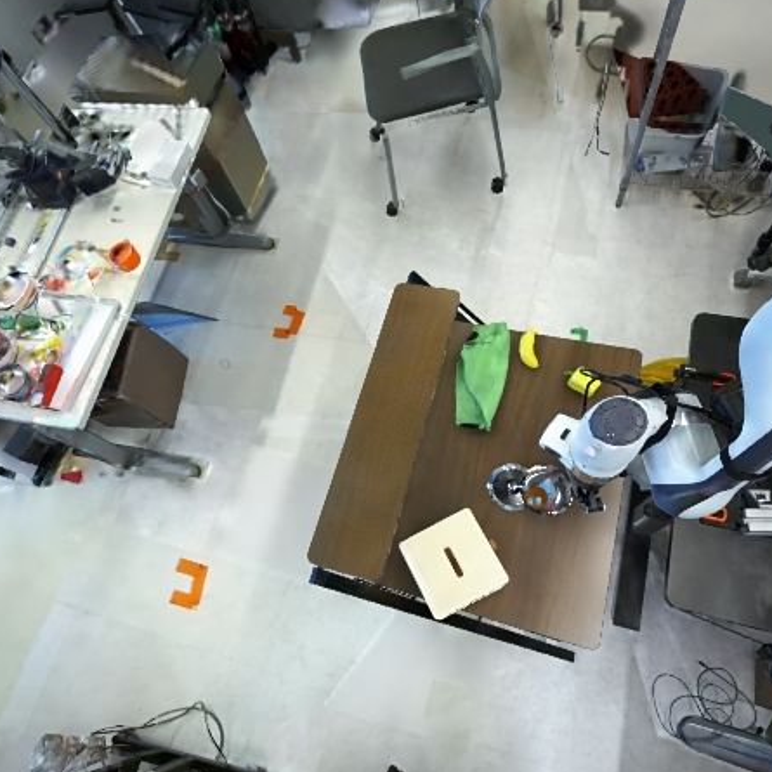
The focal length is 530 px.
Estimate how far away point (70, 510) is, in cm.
207.7
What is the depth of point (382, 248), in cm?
228.1
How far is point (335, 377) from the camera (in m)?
2.087
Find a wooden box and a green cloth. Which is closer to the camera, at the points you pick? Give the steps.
Wooden box: at (460, 547), depth ~ 97.4 cm
Green cloth: at (479, 398), depth ~ 117.2 cm
Depths: 97.4 < 117.2
Closer to the camera: wooden box
